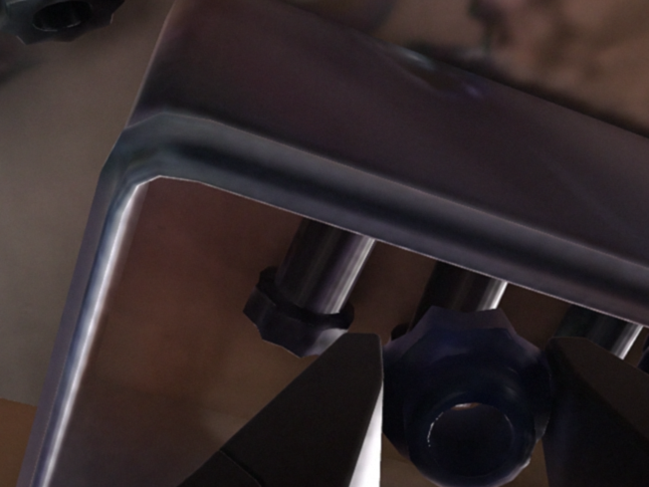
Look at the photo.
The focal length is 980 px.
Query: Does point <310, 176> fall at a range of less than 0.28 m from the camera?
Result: yes
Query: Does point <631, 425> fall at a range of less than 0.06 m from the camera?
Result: no
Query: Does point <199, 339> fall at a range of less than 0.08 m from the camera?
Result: no
